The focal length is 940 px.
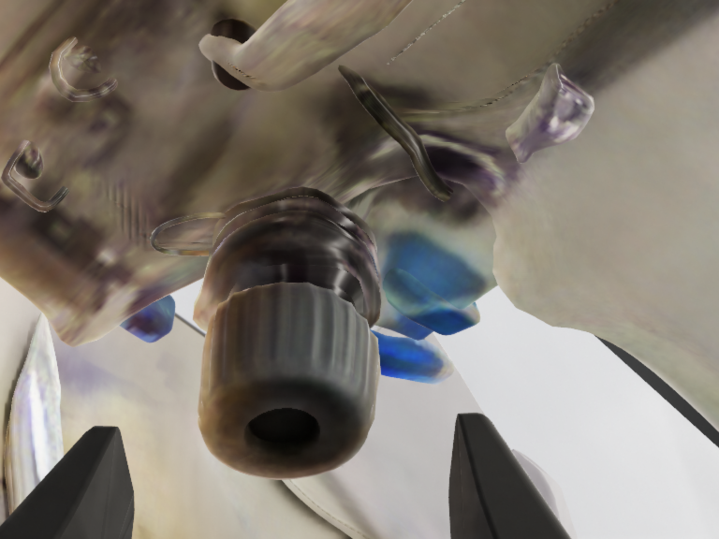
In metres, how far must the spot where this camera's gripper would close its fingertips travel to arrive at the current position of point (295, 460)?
0.008

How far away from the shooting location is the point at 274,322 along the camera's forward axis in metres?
0.110

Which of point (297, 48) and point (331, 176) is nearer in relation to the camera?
point (297, 48)

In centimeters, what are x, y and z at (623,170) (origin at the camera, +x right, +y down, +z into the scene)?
(3.5, -1.3, 12.5)

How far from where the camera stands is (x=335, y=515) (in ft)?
1.007

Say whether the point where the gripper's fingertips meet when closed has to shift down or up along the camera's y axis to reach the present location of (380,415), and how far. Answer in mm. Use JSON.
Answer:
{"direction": "down", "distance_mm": 35}

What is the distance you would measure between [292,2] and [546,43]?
36 millimetres

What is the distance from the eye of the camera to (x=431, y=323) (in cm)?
14.5

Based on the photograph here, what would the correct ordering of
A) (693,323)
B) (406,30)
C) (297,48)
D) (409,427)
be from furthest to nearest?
(409,427) → (693,323) → (406,30) → (297,48)

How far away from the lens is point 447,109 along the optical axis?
0.404 feet

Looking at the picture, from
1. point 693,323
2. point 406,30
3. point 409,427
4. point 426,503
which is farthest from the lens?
point 409,427

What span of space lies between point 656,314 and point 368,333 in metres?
0.048

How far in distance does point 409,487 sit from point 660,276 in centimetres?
23.2

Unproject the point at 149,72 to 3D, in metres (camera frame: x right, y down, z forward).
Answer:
(-0.027, -0.026, 0.122)

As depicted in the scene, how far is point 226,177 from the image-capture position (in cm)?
12.8

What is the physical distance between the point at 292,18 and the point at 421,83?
30 millimetres

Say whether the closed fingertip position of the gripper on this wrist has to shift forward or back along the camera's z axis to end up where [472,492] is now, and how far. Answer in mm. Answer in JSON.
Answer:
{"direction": "back", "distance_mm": 18}

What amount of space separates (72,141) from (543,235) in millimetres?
67

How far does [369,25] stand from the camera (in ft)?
0.307

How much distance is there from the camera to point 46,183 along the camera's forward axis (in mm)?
141

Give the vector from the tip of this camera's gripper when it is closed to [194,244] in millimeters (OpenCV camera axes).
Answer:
(-16, -25, 31)

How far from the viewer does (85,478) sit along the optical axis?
0.092 meters

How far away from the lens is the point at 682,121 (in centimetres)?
12.0

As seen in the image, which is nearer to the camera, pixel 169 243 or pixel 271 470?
pixel 271 470

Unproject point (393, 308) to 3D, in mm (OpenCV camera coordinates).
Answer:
(5, 6, 143)

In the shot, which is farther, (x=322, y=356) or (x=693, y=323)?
(x=693, y=323)

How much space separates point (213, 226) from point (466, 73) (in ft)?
0.138
